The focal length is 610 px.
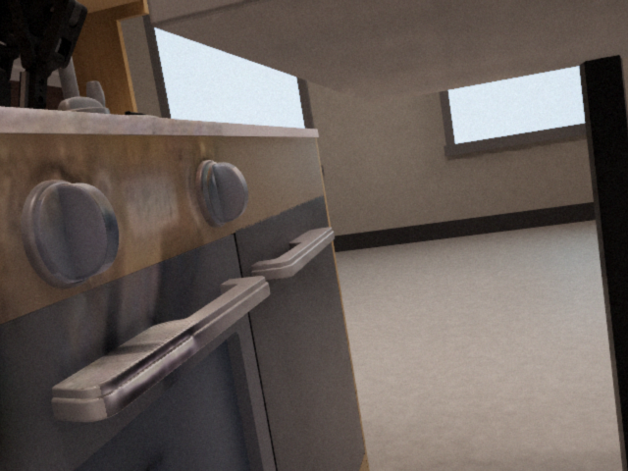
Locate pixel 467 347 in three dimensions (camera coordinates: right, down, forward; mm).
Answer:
(416, 305, 1648)

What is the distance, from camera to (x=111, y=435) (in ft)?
1.073

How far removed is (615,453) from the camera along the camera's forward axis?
1.016 m

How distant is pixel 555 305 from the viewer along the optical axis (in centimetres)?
189.9

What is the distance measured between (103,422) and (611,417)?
3.560 ft

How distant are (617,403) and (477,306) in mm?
1356

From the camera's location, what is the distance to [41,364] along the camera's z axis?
28.3cm

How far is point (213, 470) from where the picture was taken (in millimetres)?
464

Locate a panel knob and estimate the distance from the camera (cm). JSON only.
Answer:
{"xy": [82, 215], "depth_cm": 29.6}

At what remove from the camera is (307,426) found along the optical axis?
669 mm

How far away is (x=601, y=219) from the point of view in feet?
2.133

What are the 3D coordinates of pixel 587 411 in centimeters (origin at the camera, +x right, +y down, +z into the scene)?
(53.0, 34.2, 117.9)

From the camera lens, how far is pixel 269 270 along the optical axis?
0.559 meters

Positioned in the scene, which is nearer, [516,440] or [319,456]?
[319,456]

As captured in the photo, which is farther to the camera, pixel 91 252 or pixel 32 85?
pixel 32 85

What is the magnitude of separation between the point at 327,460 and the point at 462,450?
476 millimetres

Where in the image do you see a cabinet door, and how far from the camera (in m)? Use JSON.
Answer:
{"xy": [298, 342], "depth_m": 0.677}

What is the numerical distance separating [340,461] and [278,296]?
11.38 inches

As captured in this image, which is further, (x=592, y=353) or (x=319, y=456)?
(x=592, y=353)
